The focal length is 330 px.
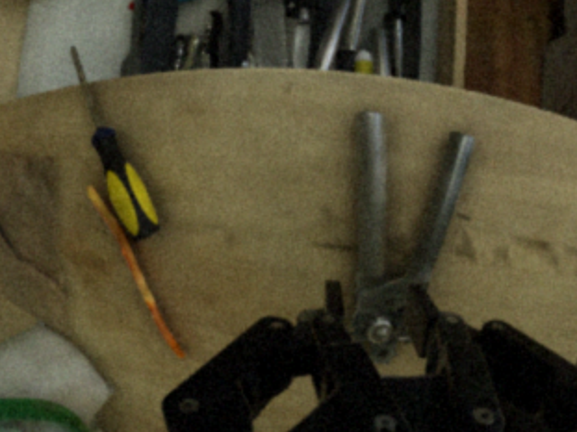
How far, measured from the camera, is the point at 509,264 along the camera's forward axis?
19.9cm

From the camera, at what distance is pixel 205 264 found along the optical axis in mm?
253

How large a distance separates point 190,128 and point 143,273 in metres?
0.13

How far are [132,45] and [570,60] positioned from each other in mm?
1081

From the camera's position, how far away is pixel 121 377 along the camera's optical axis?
0.32 metres

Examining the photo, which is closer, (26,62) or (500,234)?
(500,234)

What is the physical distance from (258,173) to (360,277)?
0.10 metres

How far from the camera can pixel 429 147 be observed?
7.77 inches

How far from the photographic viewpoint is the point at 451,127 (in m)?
0.19

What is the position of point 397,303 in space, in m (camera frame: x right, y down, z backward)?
(0.075, 0.059, -0.213)

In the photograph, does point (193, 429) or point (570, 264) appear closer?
point (193, 429)

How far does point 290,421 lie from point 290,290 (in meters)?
0.14

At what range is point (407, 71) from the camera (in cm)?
33.5

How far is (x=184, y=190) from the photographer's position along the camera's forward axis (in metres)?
0.24

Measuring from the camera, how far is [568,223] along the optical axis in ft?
0.59

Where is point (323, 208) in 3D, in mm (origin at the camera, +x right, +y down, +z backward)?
(24, -5, -222)

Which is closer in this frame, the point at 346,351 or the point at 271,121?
the point at 346,351
